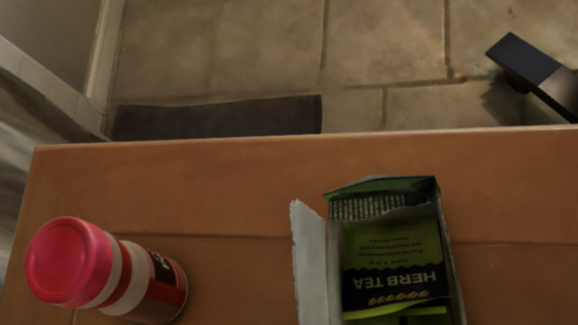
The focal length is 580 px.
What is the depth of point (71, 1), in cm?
158.9
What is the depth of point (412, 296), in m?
0.357
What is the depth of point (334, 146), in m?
0.456
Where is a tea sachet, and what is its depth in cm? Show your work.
Pixel: (414, 256)
Edges: (342, 274), (442, 260)
Apparent size = sqrt((442 - 342)**2 + (274 - 260)**2) = 101 px
Physical size ~ 6.5 cm
Depth = focal length * physical size / apparent size = 580 * 6.5 / 101 = 37.3 cm
